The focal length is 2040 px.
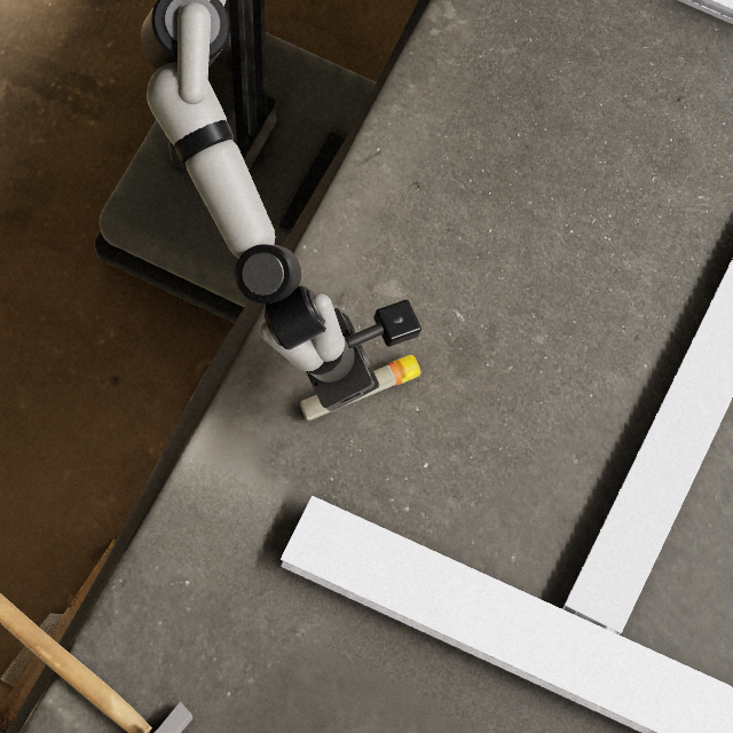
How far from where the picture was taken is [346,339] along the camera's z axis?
231.2 centimetres

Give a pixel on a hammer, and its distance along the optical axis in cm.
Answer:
[77, 670], 233.1 cm

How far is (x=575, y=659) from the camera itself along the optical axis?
92.14 inches

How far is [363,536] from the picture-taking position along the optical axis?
238.3 cm

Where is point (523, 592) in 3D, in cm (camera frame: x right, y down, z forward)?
(18.3, 26.2, 236.6)

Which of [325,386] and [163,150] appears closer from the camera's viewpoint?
[325,386]

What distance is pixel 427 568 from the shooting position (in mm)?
2372

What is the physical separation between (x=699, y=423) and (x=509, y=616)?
33.5 cm

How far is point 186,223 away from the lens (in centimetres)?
345.1

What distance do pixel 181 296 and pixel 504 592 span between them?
4.342 ft

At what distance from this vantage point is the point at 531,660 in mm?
2338

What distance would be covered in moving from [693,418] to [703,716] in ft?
1.178

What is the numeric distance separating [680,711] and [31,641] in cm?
74.7

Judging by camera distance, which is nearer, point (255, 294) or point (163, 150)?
point (255, 294)

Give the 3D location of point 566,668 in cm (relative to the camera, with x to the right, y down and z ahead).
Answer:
(22.9, 34.6, 233.6)

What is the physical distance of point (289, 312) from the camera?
2.229m

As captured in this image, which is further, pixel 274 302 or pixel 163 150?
pixel 163 150

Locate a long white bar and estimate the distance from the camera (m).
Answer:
(653, 703), 2.325 m

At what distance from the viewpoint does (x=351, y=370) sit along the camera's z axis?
2.330 metres
